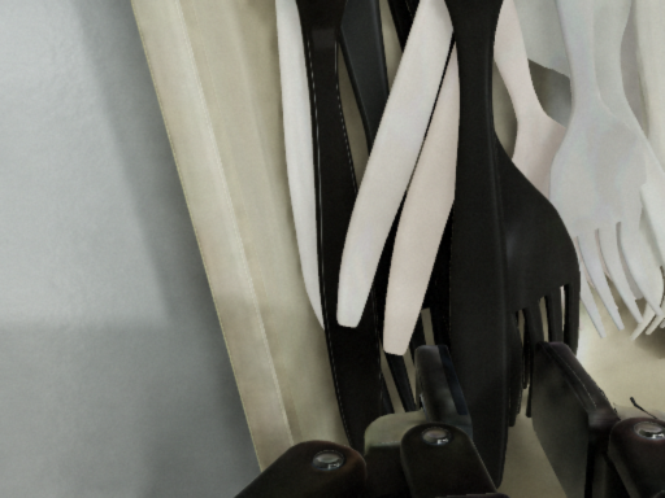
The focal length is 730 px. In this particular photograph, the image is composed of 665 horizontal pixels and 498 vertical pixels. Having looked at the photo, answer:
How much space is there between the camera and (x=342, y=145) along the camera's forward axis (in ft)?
0.53

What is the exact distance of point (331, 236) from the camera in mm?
166

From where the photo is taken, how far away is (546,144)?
182 mm

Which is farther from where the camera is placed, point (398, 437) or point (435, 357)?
point (435, 357)

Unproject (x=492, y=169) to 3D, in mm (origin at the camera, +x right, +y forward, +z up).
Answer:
(35, 158, 17)

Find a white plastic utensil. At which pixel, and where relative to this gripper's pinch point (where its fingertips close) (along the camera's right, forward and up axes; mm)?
(440,157), offset (-11, -2, 52)

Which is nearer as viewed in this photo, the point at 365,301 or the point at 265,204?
the point at 265,204

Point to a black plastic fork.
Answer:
(483,335)

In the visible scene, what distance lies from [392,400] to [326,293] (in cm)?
4.3

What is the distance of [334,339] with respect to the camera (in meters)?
0.17

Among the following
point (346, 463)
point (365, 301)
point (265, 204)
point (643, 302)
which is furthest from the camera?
point (643, 302)

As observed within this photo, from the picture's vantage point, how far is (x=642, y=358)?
0.684 ft

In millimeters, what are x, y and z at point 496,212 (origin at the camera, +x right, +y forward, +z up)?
(36, 160, 8)

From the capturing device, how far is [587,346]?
0.686 feet

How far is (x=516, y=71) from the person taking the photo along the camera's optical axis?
0.17 meters

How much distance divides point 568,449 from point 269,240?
0.07m

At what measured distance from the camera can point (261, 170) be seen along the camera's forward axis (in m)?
0.15

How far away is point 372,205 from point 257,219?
3.7 cm

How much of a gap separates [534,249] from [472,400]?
0.124 ft
